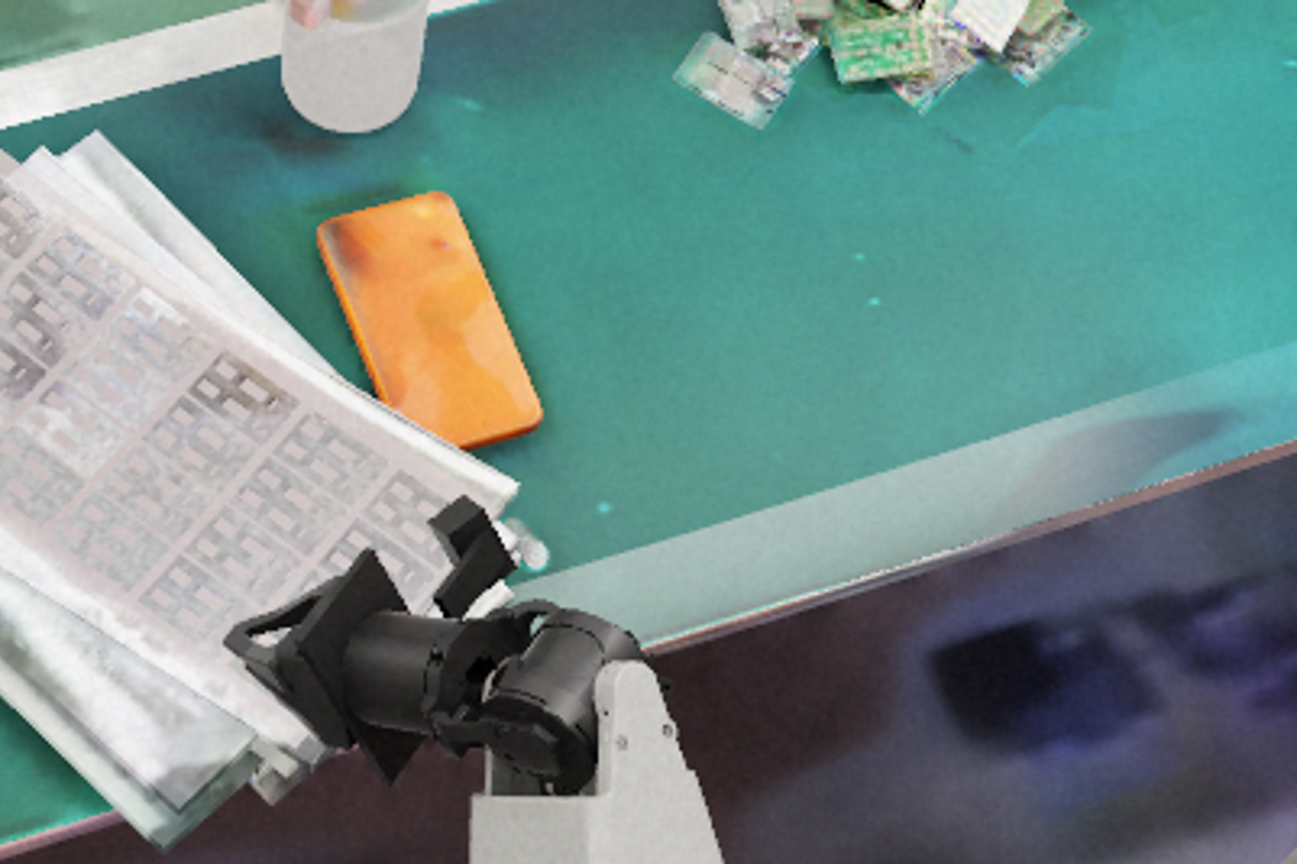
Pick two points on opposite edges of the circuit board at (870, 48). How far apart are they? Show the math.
Physical size: about 6.6 cm
Edge pixels: (834, 56), (937, 36)
Size in pixels = sqrt((937 - 834)^2 + (56 - 36)^2) = 105 px
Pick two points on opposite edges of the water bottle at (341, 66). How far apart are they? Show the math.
Physical size: about 8.4 cm
Edge pixels: (281, 66), (420, 66)
Size in pixels = 420 - 281 = 139 px
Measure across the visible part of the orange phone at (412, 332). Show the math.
Physical size: about 8.7 cm
Edge pixels: (362, 353), (494, 300)
Size in pixels = sqrt((494 - 362)^2 + (353 - 300)^2) = 142 px
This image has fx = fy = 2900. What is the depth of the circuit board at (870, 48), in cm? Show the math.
Depth = focal length * physical size / size in pixels = 2900 * 6.6 / 105 = 182.3 cm
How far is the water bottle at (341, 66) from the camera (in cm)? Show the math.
Depth = focal length * physical size / size in pixels = 2900 * 8.4 / 139 = 175.3 cm
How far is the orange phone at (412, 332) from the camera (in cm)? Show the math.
Depth = focal length * physical size / size in pixels = 2900 * 8.7 / 142 = 177.7 cm
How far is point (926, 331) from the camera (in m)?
1.743
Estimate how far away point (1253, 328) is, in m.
1.758
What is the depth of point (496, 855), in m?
1.352
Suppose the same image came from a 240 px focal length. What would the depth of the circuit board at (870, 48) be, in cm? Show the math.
Depth = focal length * physical size / size in pixels = 240 * 6.6 / 105 = 15.1 cm
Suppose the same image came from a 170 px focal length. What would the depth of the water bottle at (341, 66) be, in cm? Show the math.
Depth = focal length * physical size / size in pixels = 170 * 8.4 / 139 = 10.3 cm
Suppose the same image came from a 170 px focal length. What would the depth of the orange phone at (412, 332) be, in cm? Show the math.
Depth = focal length * physical size / size in pixels = 170 * 8.7 / 142 = 10.4 cm
